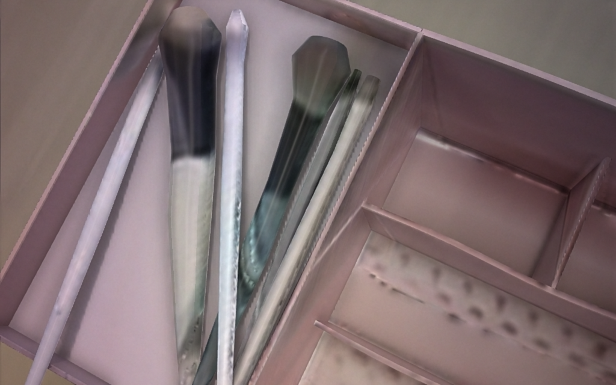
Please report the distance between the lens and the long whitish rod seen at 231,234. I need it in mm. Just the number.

232

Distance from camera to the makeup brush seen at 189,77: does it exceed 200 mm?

yes

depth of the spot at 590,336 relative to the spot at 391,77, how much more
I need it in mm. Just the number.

56

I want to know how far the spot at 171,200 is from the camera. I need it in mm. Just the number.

242

